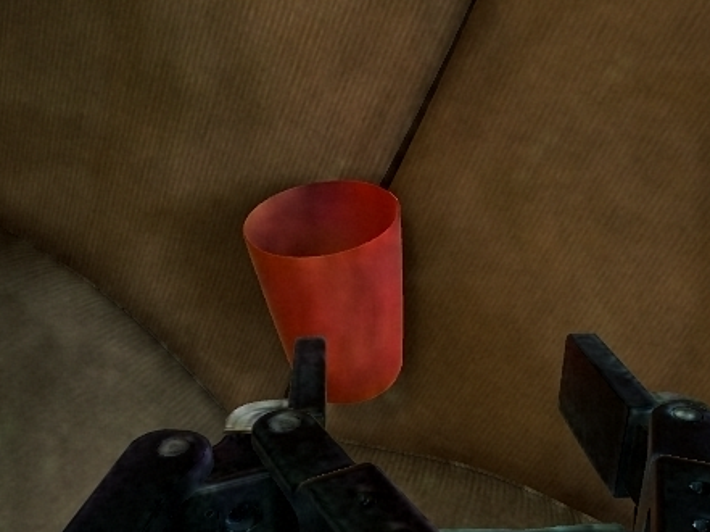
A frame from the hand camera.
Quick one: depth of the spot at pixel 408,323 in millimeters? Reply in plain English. Roughly 378 mm from the viewpoint.
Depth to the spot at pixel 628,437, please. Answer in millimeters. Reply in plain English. It's 133 mm away.
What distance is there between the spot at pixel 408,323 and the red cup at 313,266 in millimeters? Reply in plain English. 101 mm
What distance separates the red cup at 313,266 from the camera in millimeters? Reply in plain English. Around 294 mm.
